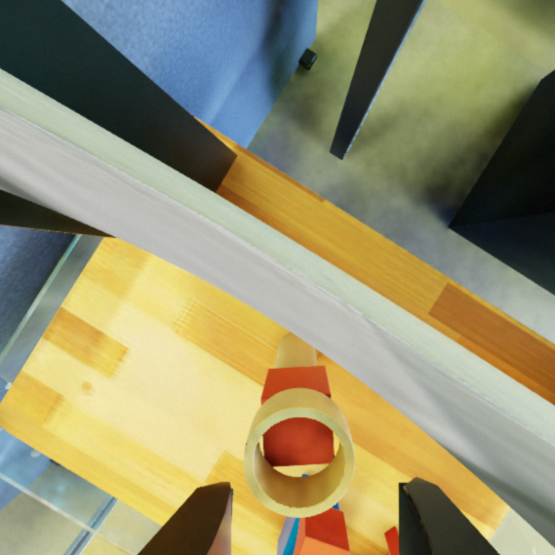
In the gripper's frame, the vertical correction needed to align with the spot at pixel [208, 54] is 30.6 cm up.
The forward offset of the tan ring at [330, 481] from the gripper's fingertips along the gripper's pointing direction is 1.9 cm.
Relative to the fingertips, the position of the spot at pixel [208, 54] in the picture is higher.
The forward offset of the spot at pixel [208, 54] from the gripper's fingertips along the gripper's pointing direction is 25.5 cm.
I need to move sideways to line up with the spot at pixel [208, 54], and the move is 11.4 cm to the left.
